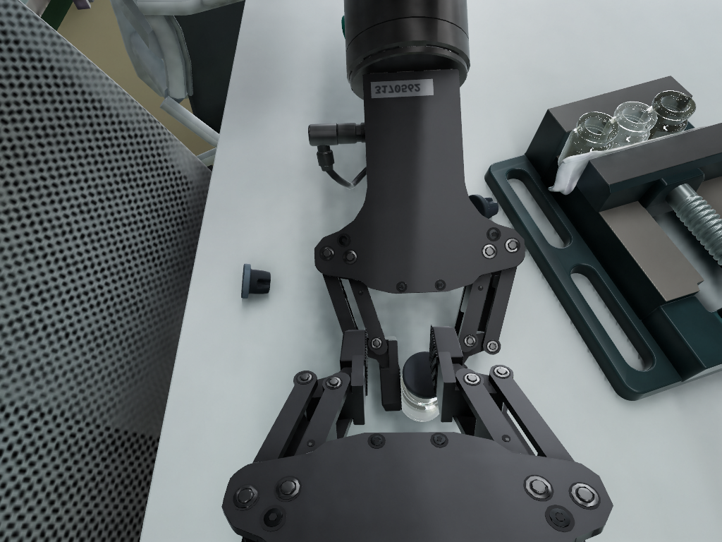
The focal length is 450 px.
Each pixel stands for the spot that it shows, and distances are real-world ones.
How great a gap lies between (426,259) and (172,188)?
0.584 feet

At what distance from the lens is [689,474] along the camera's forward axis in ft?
0.64

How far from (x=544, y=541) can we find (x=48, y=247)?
236 mm

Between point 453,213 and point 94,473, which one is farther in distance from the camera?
point 94,473

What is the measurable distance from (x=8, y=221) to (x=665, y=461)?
310mm

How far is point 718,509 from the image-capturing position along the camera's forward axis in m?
0.19

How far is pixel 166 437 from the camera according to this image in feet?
0.70

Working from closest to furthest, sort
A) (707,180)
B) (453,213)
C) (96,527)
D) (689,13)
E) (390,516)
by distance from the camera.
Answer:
(390,516) → (453,213) → (96,527) → (707,180) → (689,13)

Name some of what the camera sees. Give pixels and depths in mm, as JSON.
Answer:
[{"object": "bench vise", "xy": [678, 346], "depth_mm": 205}, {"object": "white crumpled sheet", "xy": [573, 171], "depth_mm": 236}, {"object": "clear glass vial", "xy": [601, 131], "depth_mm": 239}, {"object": "dark rubber stopper", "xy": [261, 284], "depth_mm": 244}]

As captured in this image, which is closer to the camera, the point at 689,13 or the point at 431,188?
the point at 431,188

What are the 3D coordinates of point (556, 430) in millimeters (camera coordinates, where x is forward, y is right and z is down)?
(206, 89, 73)

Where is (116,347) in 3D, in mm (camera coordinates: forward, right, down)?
(242, -130, 41)

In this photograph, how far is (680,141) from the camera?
23.3cm

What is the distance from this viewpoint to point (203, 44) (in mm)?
882

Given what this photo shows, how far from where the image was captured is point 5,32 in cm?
21.0

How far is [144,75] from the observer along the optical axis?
88.4 cm

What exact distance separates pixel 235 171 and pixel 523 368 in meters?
0.21

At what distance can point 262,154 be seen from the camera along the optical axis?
0.31 m
